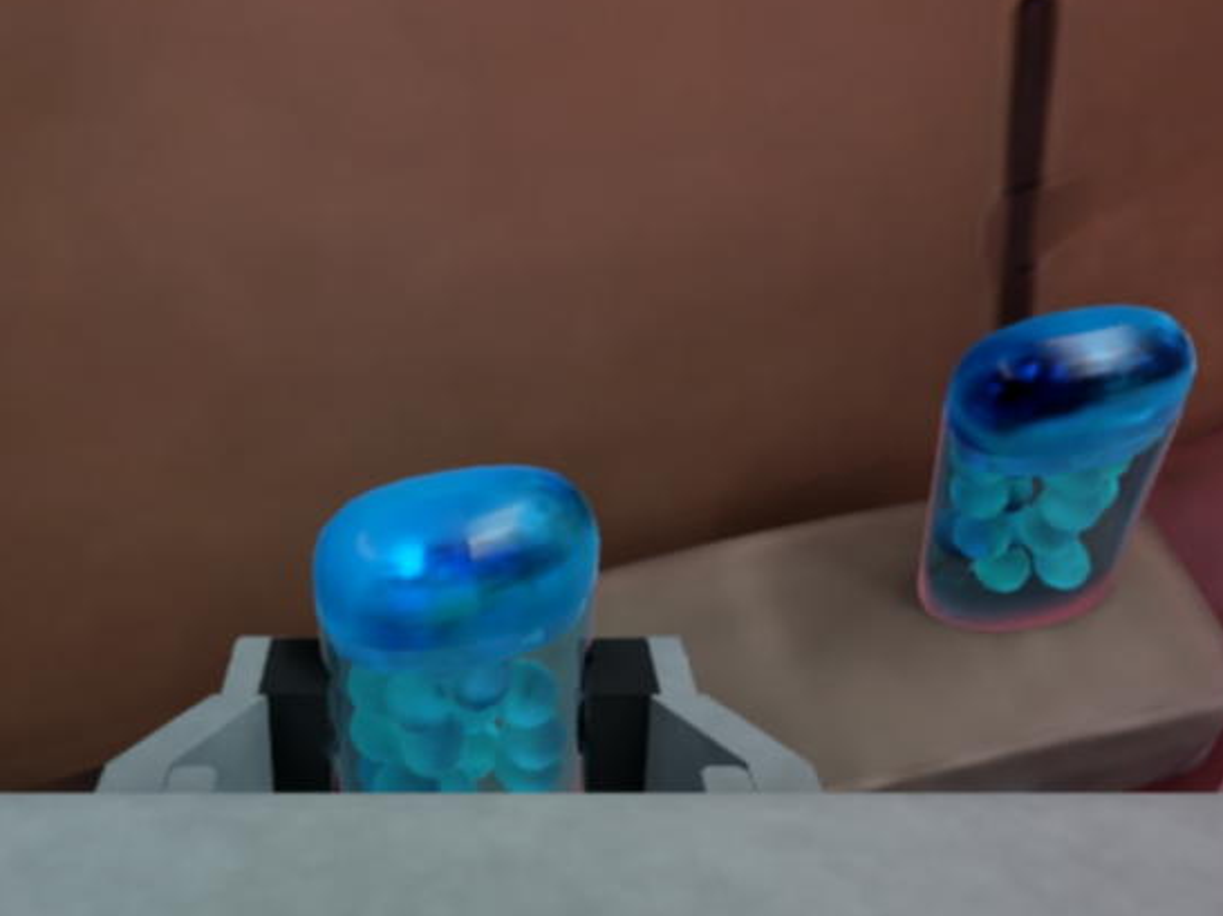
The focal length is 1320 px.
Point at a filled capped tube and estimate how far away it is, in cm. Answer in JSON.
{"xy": [1022, 567], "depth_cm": 22.9}
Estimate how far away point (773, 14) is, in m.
0.21
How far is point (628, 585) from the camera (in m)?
0.27
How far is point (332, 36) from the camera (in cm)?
19.7
